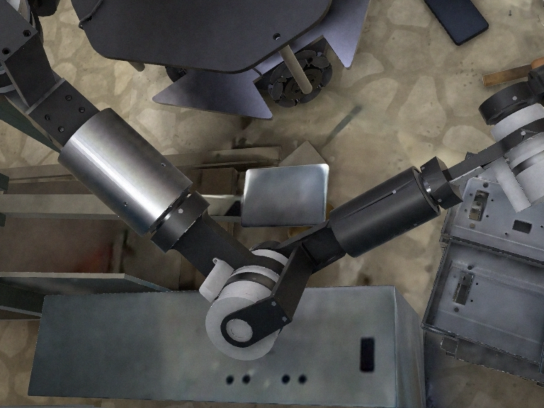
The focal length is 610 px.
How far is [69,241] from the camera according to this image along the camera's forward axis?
1375 mm

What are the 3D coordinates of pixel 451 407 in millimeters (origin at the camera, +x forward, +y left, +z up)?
(1044, -306, -347)

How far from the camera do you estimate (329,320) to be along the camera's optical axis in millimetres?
819

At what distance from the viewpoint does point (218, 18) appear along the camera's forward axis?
1038mm

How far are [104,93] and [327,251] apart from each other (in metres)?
0.949

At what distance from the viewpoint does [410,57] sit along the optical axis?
1257mm

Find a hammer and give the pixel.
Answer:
[525,69]

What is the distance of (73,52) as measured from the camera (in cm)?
155.9

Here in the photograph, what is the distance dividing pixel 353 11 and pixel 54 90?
0.683 m

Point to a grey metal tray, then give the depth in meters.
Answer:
(517, 295), 0.897 meters

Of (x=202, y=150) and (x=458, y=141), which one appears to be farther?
(x=202, y=150)

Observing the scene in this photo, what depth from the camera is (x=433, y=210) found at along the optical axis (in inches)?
25.97

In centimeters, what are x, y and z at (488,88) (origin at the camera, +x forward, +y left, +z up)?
(118.6, -41.8, 22.4)

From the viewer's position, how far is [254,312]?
628 mm

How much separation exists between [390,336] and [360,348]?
0.041 metres

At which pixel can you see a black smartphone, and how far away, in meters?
(469,22), 1.226 meters

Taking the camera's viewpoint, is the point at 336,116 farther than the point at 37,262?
No

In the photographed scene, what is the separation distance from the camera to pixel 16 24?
0.548 m

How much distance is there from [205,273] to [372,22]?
81.3 centimetres

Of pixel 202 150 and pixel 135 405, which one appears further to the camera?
pixel 202 150
